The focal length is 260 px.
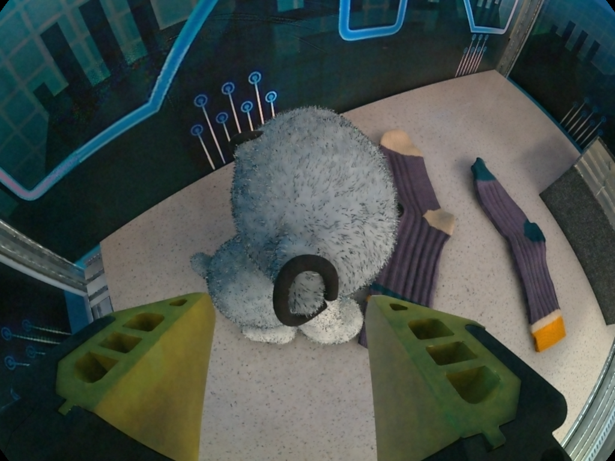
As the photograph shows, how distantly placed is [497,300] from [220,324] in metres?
0.363

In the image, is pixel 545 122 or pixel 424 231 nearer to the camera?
pixel 424 231

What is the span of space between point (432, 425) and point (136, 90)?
32.3 centimetres

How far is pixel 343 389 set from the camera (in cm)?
24.7

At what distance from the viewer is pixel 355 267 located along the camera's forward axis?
0.117m

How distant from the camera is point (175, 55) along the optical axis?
20.2 cm

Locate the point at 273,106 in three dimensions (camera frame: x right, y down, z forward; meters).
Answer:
(-0.048, -0.177, 0.340)

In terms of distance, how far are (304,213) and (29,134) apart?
30.6 cm

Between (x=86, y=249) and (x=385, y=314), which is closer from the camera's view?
(x=385, y=314)

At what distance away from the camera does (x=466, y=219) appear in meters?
0.334

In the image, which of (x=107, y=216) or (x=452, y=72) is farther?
(x=452, y=72)

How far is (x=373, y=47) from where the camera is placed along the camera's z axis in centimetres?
33.0

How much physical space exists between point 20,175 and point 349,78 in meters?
0.483

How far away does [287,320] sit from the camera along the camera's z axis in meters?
0.104

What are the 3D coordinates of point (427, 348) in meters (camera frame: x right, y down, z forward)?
(0.028, 0.027, 0.051)

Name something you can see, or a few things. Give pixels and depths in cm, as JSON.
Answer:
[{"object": "purple sock", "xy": [487, 186], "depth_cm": 33.3}]

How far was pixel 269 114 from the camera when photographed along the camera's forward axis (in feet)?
1.140

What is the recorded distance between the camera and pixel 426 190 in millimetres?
341
